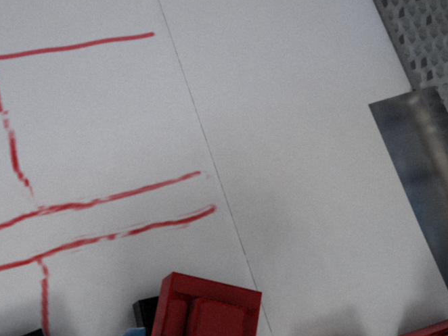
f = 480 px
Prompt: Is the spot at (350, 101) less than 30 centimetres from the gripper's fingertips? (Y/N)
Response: Y

